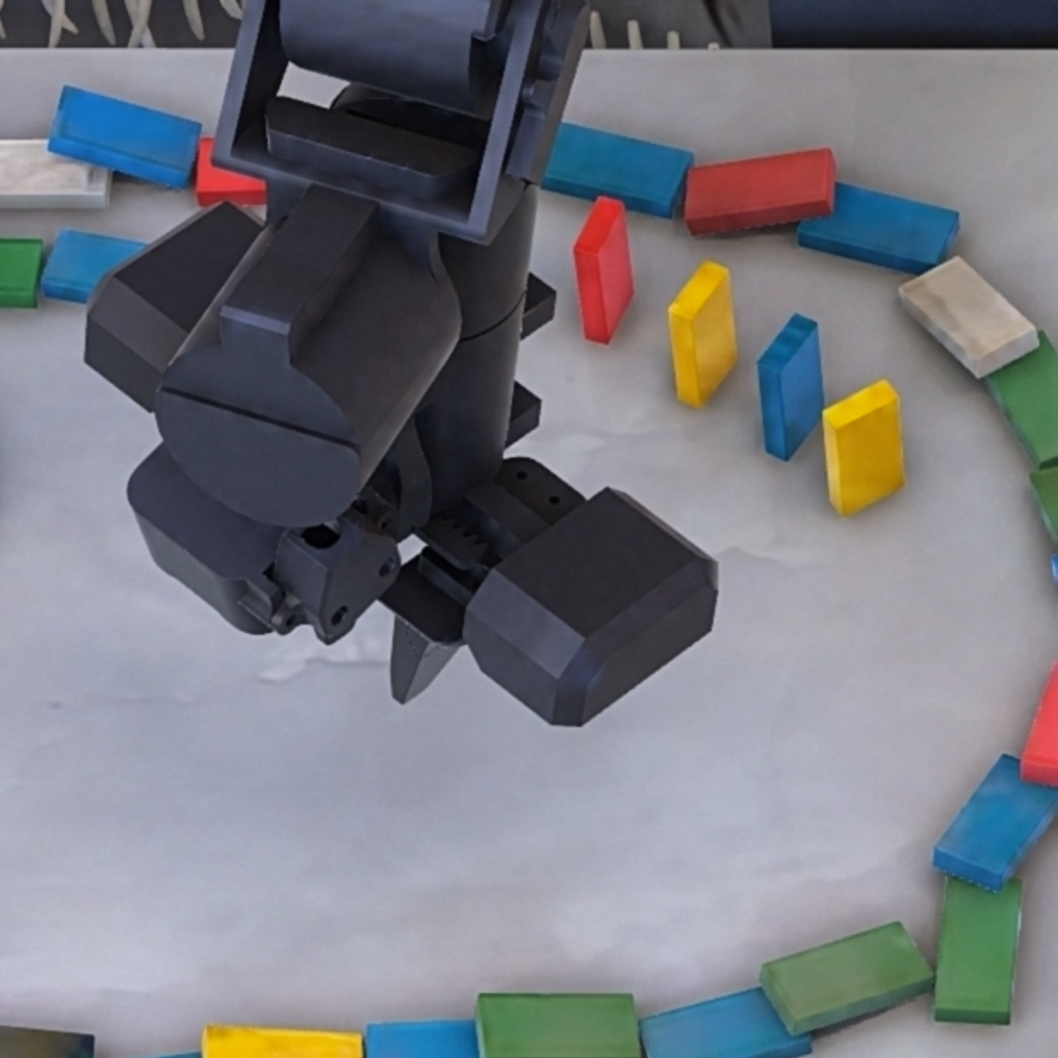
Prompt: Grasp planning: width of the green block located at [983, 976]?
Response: About 0.02 meters across.

